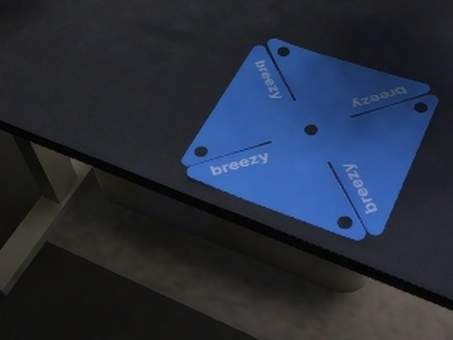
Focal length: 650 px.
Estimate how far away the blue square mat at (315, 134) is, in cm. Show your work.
Physical size ≈ 20.9 cm
Edge pixels: (219, 98), (408, 169)
Size in pixels = √((408 − 219)² + (169 − 98)²) = 202 px
Depth = focal length × physical size ÷ size in pixels = 650 × 20.9 ÷ 202 = 67.3 cm
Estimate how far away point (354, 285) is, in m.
1.386
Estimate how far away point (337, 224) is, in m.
0.601
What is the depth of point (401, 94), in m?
0.677
